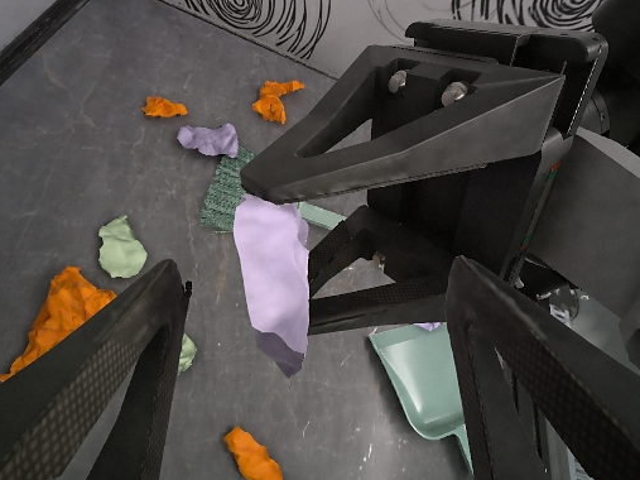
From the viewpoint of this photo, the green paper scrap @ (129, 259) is 39 centimetres away.
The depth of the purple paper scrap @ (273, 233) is 8 centimetres.
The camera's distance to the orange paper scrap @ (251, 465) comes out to 34 centimetres.
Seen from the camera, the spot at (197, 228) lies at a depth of 44 centimetres.
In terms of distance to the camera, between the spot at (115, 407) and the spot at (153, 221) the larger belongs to the spot at (153, 221).
